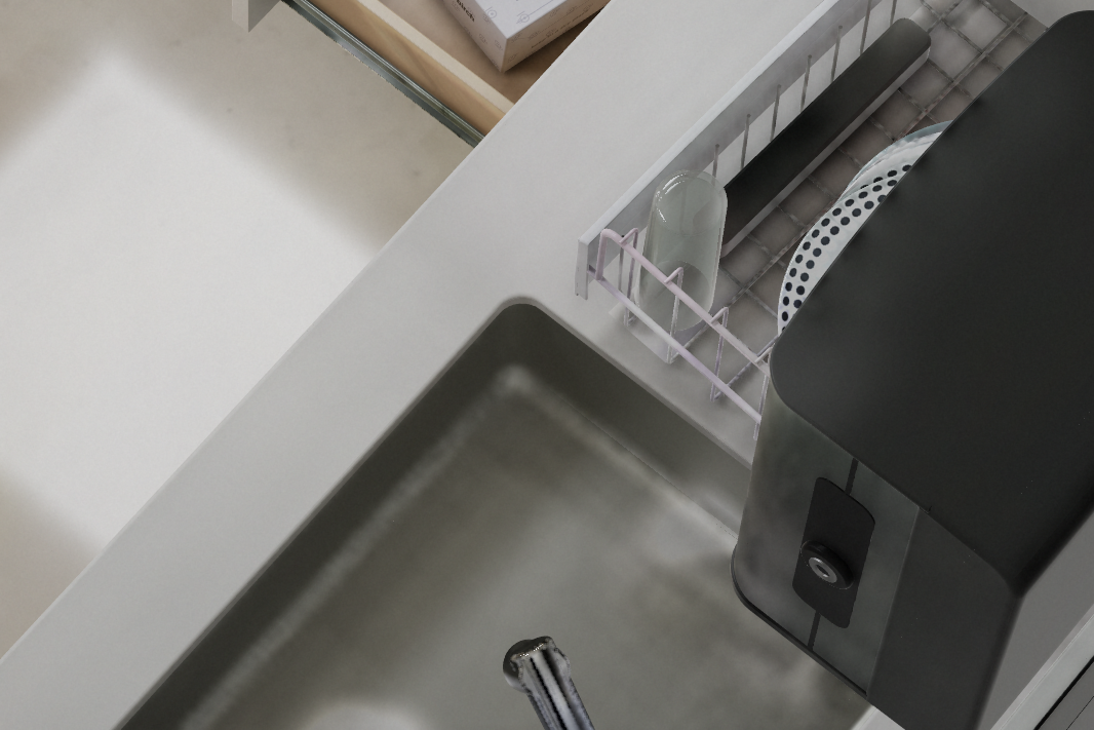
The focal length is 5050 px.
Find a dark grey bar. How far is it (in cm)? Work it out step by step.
Pixel: (755, 191)
Opposite edges: (796, 117), (831, 153)
Span in pixels = √((831 - 796)² + (153 - 117)²) = 50 px
Actual span ≈ 4.0 cm
Depth = focal length × actual span / span in pixels = 5050 × 4.0 / 50 = 404.0 cm
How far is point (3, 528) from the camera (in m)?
4.660
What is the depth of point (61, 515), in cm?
466.9
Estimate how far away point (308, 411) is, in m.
3.803
